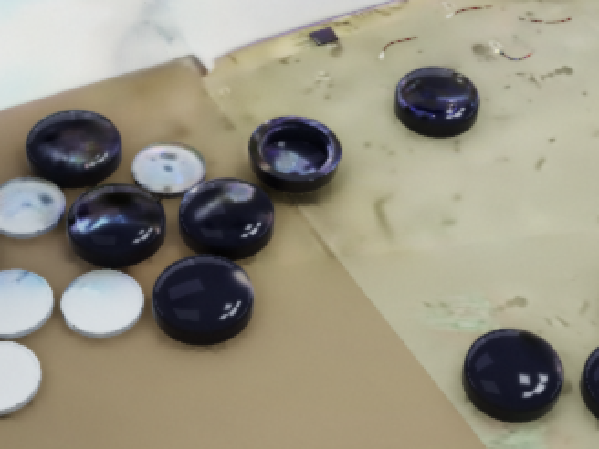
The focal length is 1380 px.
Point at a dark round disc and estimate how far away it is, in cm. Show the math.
Location: (503, 364)
Edge pixels: (462, 375), (564, 375)
Size in pixels = 564 − 462 = 102 px
Real size ≈ 6.3 cm
Distance from the camera = focal length × real size / size in pixels = 1380 × 6.3 / 102 = 85.2 cm
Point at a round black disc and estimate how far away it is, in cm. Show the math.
Location: (66, 139)
Edge pixels: (25, 149), (122, 149)
Size in pixels = 122 − 25 = 97 px
Real size ≈ 6.3 cm
Distance from the camera = focal length × real size / size in pixels = 1380 × 6.3 / 97 = 89.6 cm
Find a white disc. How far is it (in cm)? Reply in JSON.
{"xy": [19, 210], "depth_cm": 90.2}
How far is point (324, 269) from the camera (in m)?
0.910
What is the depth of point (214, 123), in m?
0.987
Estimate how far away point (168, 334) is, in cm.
85.4
